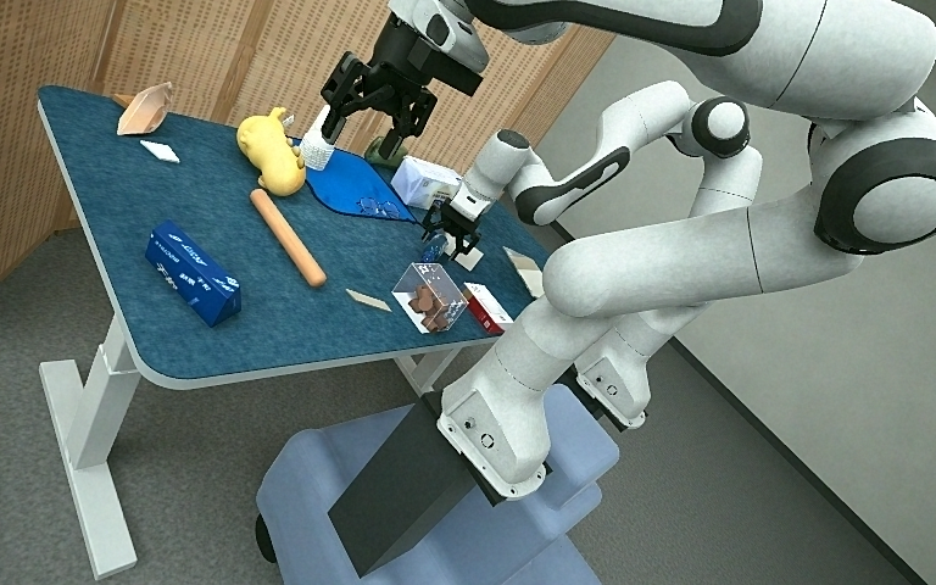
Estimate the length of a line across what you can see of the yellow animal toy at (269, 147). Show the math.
Actual span ≈ 18.0 cm
Endpoints: (262, 116), (282, 196)
Span in pixels = sqrt((282 - 262)^2 + (196 - 116)^2) = 82 px
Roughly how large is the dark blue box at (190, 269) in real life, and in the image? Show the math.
Actual span ≈ 15.7 cm
Endpoints: (153, 229), (233, 315)
Span in pixels = sqrt((233 - 153)^2 + (315 - 229)^2) = 117 px
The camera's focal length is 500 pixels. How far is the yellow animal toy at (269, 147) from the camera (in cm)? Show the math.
Distance from the camera = focal length * actual span / span in pixels = 500 * 18.0 / 82 = 109.8 cm
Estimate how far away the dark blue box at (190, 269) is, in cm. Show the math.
Distance from the camera = focal length * actual span / span in pixels = 500 * 15.7 / 117 = 67.1 cm
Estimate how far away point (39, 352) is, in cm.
128.6
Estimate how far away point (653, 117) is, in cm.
102.6
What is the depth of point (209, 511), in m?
1.23
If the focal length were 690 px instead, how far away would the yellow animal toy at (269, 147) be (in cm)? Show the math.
Distance from the camera = focal length * actual span / span in pixels = 690 * 18.0 / 82 = 151.5 cm
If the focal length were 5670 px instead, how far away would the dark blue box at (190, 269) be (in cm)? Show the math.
Distance from the camera = focal length * actual span / span in pixels = 5670 * 15.7 / 117 = 760.8 cm
